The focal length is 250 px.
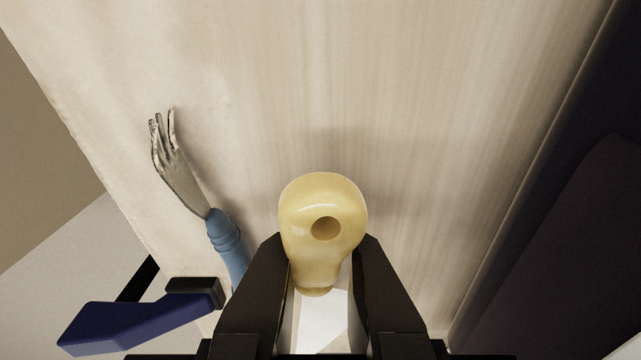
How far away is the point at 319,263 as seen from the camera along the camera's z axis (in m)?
0.081

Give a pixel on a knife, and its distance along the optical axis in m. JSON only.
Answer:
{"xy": [325, 219], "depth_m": 0.077}

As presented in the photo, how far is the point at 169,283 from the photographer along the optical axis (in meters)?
0.158

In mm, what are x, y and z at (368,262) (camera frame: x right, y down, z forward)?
(15, 26, 78)

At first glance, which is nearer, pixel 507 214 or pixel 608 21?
pixel 608 21

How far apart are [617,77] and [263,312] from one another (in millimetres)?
120

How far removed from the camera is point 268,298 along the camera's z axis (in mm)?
68

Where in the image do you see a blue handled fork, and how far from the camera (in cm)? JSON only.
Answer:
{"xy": [183, 177], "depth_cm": 10.6}

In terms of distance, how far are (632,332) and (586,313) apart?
1.1 centimetres

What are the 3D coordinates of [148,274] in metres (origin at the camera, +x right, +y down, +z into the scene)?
(-0.124, 0.068, 0.176)

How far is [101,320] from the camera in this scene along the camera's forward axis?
0.143 m

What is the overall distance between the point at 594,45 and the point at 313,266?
0.380 ft

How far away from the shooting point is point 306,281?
8.8 cm

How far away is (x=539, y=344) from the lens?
0.094 metres

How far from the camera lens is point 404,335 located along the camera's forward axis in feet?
0.190

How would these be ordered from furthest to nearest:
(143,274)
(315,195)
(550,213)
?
(143,274), (550,213), (315,195)

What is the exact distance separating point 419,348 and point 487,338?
103 mm

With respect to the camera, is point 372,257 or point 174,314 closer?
point 372,257

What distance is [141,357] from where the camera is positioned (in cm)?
6.3
